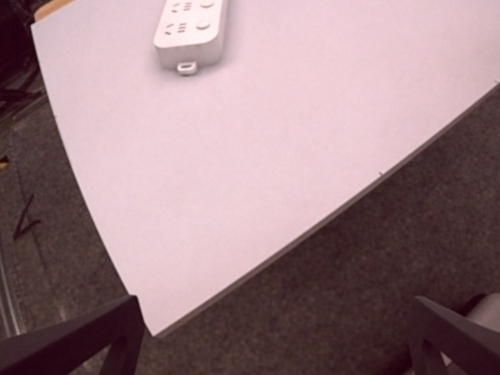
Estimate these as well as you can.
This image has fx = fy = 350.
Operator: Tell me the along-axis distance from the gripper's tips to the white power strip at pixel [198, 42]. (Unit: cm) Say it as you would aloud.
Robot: Twenty-six centimetres.
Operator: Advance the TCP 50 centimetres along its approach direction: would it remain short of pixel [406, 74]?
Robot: No.
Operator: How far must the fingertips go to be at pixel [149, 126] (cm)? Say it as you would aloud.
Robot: Twenty-five centimetres.
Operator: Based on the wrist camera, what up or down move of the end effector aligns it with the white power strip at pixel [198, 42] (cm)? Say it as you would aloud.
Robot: Up by ten centimetres.
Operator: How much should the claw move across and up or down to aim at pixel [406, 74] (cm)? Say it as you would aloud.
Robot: Right by thirteen centimetres, then up by seven centimetres.
